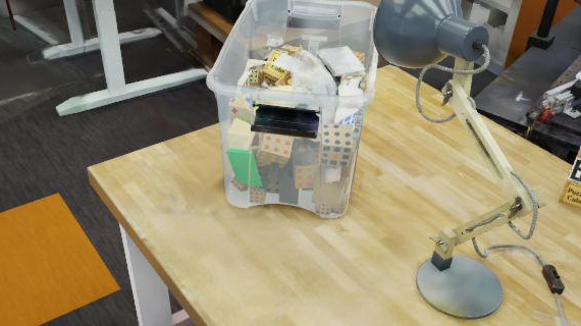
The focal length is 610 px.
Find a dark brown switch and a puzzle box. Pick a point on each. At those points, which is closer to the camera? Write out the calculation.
Dark brown switch: pixel (546, 272), depth ≈ 108.6 cm
Puzzle box: pixel (579, 193), depth ≈ 123.0 cm
Depths: 108.6 < 123.0
Closer: dark brown switch
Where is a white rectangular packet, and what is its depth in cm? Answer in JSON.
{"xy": [346, 58], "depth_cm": 134.6}
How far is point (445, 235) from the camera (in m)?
1.051
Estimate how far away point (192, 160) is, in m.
1.355
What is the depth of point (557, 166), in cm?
136.8
